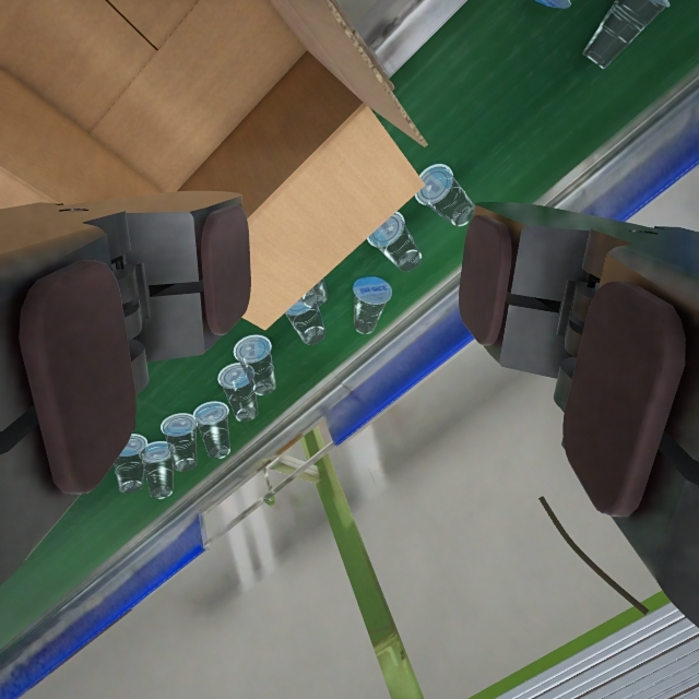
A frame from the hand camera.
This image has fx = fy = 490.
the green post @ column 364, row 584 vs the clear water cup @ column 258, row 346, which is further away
the green post
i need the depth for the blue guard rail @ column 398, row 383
864 millimeters
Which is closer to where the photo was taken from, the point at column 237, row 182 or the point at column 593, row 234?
the point at column 593, row 234
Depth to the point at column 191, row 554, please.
994 millimeters
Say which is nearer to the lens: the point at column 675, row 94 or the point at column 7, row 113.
the point at column 7, row 113
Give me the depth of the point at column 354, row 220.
450 millimeters
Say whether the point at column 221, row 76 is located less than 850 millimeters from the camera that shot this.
yes
